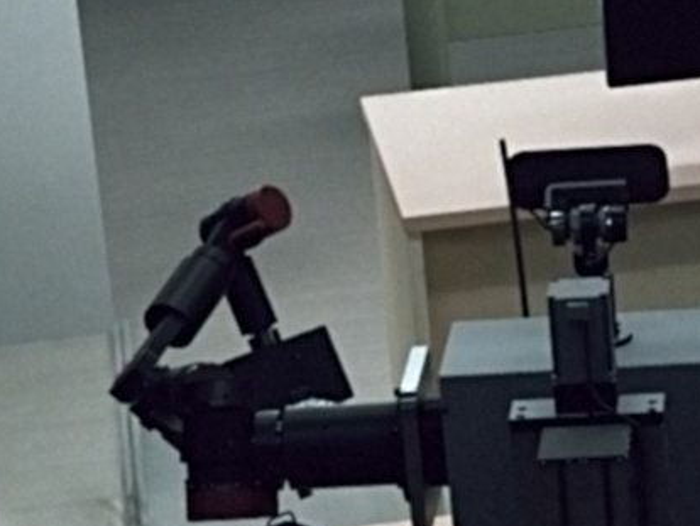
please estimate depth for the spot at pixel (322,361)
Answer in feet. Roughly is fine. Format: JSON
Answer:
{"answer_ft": 15}
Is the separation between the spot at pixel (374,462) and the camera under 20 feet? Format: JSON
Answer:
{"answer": true}
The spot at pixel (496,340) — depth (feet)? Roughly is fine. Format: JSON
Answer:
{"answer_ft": 13}
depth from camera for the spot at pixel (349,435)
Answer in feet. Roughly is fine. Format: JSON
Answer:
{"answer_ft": 13}
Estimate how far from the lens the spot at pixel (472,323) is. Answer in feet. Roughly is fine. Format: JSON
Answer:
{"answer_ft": 13}
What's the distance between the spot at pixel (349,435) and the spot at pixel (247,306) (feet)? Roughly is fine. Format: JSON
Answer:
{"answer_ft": 2}
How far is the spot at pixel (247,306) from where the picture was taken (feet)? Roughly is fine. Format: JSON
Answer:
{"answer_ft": 14}
